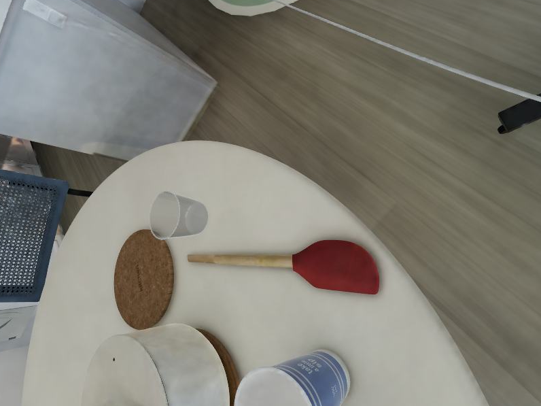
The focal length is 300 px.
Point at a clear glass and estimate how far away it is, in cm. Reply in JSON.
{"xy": [184, 222], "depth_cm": 45.9}
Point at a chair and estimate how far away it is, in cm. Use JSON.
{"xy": [63, 189], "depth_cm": 114.6}
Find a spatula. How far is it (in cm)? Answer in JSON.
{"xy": [336, 267], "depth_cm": 36.1}
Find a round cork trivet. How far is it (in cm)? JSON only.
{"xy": [136, 260], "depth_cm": 59.6}
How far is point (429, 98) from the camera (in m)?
1.055
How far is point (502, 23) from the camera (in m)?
0.959
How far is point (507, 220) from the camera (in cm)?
89.1
